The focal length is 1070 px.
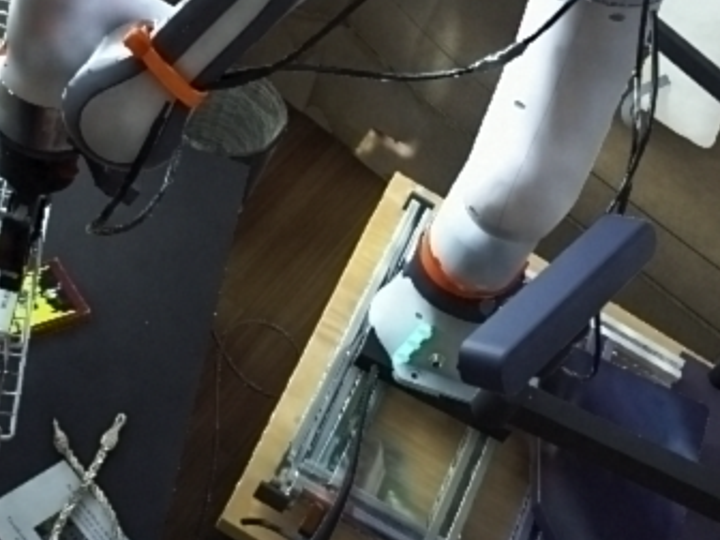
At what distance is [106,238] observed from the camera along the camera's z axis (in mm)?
1651

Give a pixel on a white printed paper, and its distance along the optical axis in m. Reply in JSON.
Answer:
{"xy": [26, 504], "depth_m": 1.355}

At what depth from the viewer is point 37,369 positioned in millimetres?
1477

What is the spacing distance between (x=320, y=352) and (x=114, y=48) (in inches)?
21.30

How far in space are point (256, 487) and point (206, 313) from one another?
500 mm

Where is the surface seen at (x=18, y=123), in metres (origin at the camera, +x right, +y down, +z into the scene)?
(-0.303, -0.130, 0.954)

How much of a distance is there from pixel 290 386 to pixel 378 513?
0.190 m

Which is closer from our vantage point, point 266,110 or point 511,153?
point 511,153

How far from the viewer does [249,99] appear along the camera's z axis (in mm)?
2219

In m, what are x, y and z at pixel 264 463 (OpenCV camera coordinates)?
(-0.107, 0.217, 1.195)

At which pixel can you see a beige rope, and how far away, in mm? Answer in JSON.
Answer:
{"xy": [110, 433], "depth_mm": 1436}

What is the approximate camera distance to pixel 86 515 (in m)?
1.372

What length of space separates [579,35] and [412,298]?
1.321 feet

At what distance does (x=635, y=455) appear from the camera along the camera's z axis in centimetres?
69.9

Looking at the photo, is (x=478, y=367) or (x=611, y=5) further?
(x=611, y=5)

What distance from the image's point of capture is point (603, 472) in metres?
1.262

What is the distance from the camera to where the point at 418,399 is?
126.7 centimetres

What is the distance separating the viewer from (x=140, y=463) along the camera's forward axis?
144.3cm

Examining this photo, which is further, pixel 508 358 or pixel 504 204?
pixel 504 204
